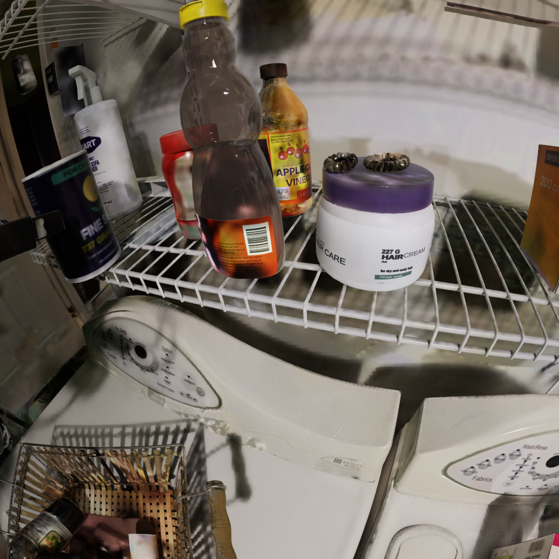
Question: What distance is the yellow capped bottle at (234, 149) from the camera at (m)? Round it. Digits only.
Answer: 0.18

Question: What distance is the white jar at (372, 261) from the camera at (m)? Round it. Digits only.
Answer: 0.19

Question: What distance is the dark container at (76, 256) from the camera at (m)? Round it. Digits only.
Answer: 0.26

